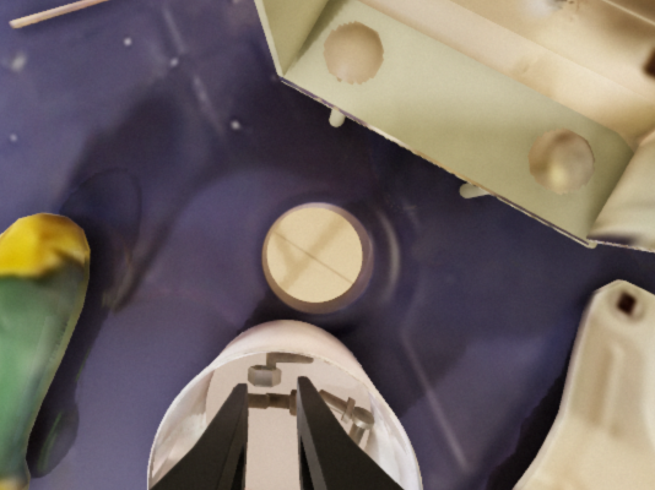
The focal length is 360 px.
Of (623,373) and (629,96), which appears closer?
(629,96)

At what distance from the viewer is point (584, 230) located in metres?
0.086

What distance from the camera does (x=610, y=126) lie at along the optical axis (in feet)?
0.281

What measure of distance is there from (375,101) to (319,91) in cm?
1.3

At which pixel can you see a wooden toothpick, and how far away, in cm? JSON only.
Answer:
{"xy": [28, 20], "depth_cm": 11.0}

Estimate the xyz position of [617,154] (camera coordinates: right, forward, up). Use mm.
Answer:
(61, 86, 20)

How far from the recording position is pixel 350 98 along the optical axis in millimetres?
80

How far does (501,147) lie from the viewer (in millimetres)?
83

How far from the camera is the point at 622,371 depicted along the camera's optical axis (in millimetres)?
131

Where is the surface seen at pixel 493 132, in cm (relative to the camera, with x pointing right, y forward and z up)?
(3.5, 8.3, 2.5)

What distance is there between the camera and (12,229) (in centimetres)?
9.5

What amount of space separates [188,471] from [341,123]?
0.347 ft

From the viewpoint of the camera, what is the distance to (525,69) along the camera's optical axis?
82 mm

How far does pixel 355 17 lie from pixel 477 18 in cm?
2.6

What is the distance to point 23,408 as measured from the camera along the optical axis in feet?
0.339

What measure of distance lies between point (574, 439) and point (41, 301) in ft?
0.538

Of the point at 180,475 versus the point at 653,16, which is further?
the point at 653,16

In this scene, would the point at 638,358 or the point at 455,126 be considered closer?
the point at 455,126
